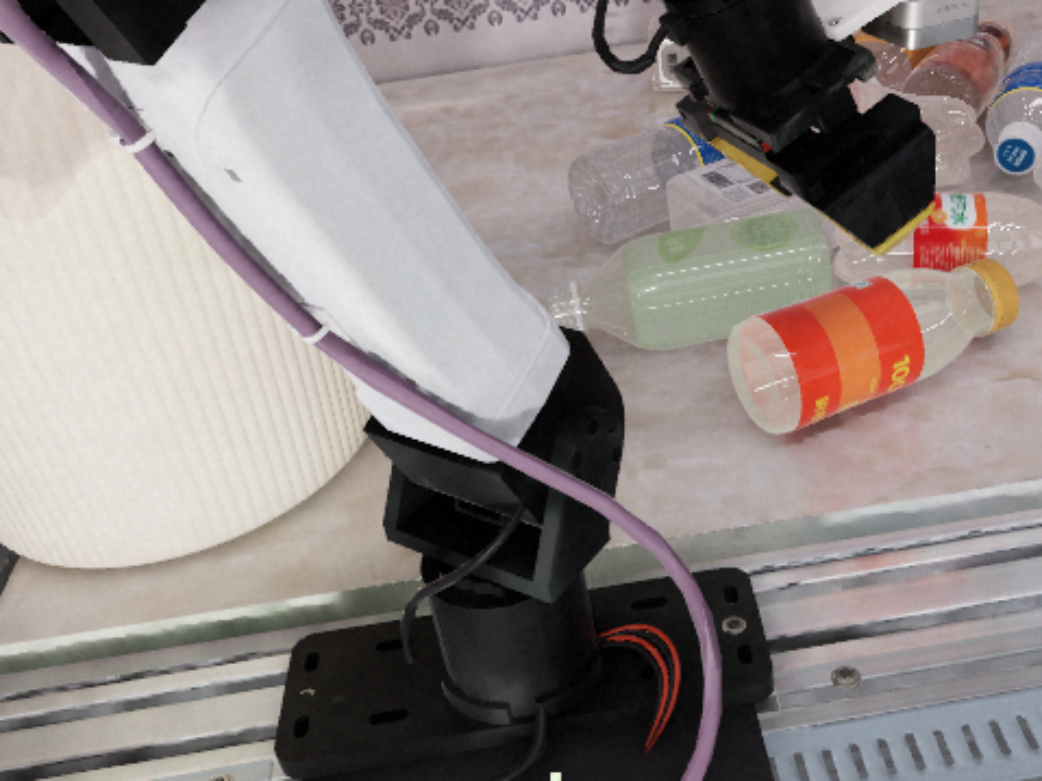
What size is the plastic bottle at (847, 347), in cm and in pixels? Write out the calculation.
Real size ≈ 15.2 cm
Endpoints: (733, 386), (1000, 297)
Apparent size = √((1000 - 733)² + (386 - 297)²) = 281 px
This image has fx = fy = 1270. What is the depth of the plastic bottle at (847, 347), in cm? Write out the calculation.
Distance = focal length × real size / apparent size = 1270 × 15.2 / 281 = 68.7 cm
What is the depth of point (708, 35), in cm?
53.4
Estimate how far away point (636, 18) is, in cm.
120.3
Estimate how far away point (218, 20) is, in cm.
29.8
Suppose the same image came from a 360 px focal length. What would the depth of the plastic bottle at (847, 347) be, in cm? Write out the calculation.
Distance = focal length × real size / apparent size = 360 × 15.2 / 281 = 19.5 cm
